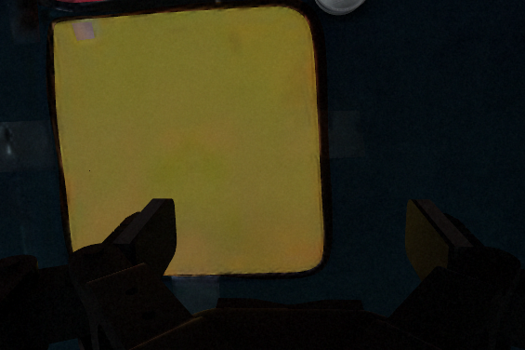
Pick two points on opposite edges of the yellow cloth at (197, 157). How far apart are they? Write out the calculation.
True span ≈ 33.5 cm
Edge pixels: (58, 172), (363, 141)
Apparent span = √((363 − 58)² + (172 − 141)²) = 307 px
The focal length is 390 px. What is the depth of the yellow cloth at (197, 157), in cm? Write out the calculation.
Distance = focal length × true span ÷ apparent span = 390 × 33.5 ÷ 307 = 42.6 cm
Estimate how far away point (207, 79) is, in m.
0.414
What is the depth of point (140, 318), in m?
0.069
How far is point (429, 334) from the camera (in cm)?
6.5
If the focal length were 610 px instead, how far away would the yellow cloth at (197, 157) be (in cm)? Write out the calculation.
Distance = focal length × true span ÷ apparent span = 610 × 33.5 ÷ 307 = 66.6 cm
